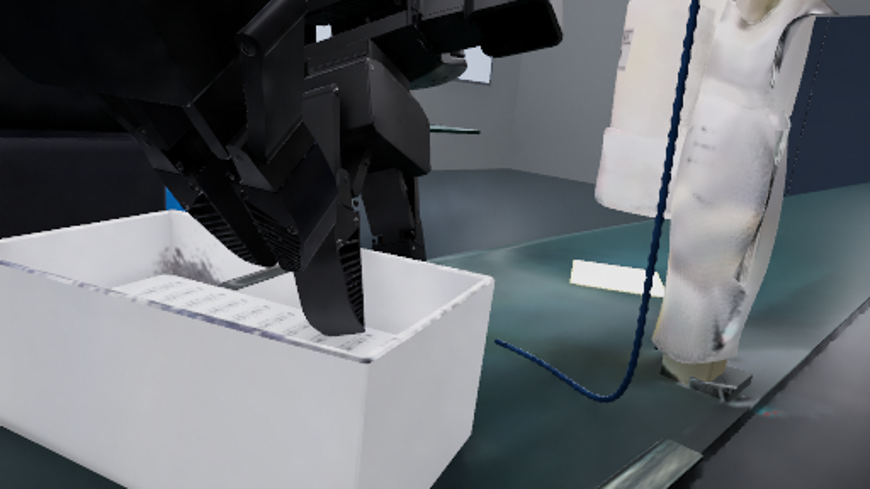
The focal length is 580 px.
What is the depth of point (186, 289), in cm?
34.0
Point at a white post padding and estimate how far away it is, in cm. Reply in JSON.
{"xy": [723, 134], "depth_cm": 35.1}
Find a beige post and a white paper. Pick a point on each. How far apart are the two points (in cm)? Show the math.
Beige post: at (672, 367), depth ≈ 39.9 cm
White paper: at (585, 277), depth ≈ 62.5 cm
Difference across the image ≈ 4.9 cm
Depth difference = 62.5 - 39.9 = 22.6 cm
Straight-line distance = √(difference across the image² + depth difference²) = √(4.9² + 22.6²) = 23.1 cm
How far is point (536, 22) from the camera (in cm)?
34.3
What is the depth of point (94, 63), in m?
0.159
